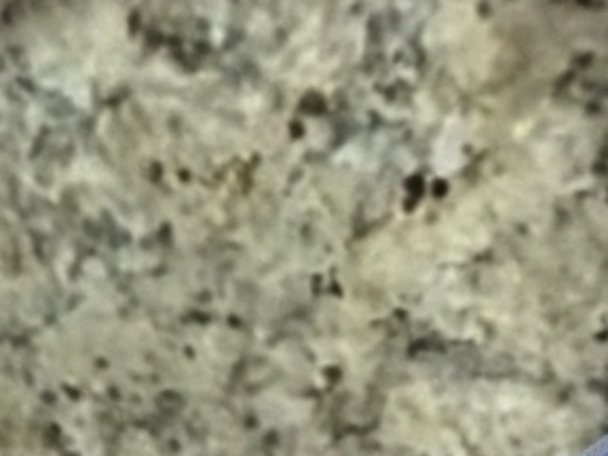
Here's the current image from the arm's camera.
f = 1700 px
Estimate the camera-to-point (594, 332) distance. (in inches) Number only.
13.2
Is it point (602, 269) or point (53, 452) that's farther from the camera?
point (53, 452)
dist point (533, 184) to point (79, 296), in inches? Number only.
4.3
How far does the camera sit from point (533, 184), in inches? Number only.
13.1
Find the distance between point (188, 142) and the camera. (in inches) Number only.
14.2
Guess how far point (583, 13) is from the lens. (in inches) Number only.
12.7
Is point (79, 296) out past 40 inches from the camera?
nope
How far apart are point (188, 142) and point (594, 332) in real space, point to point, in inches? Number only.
3.6
